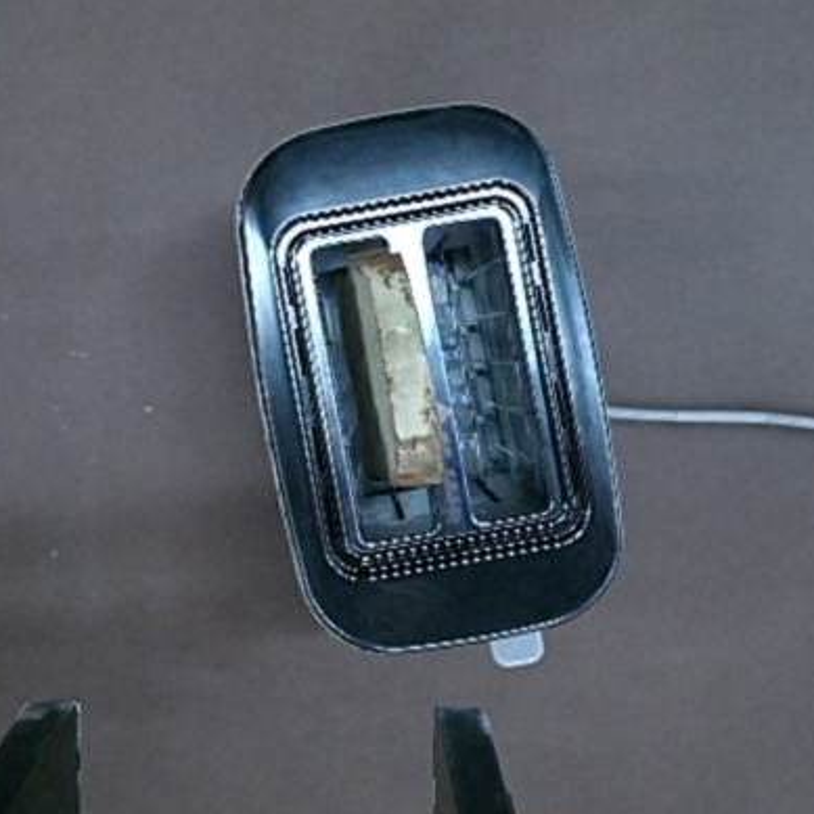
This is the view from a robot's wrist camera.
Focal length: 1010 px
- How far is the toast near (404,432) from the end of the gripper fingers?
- 0.278 m
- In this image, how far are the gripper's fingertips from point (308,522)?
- 0.312 m
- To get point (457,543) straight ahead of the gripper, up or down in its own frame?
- down
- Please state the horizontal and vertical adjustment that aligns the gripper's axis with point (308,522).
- left by 0.004 m, then down by 0.043 m
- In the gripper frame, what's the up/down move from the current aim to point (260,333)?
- up by 0.043 m
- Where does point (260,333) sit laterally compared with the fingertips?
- left by 0.026 m
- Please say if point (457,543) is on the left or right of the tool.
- right
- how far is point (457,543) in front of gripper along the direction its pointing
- 0.307 m
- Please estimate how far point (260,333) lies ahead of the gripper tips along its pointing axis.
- 0.319 m
